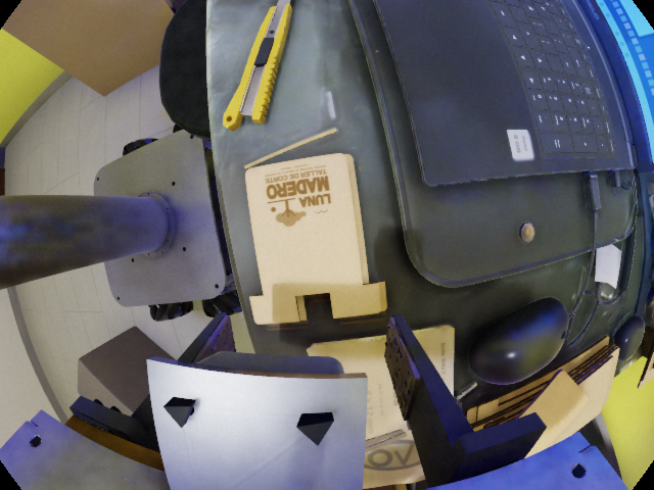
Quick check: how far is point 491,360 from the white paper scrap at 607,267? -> 14.9 cm.
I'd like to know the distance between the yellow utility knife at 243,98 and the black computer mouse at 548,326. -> 27.4 cm.
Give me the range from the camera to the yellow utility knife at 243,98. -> 15.9 cm.
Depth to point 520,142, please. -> 13.2 cm.
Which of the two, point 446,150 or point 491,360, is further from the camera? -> Point 491,360.
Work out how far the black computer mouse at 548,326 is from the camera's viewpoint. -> 14.7 cm.
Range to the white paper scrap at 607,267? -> 14.8 cm.
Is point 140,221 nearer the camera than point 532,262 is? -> No.
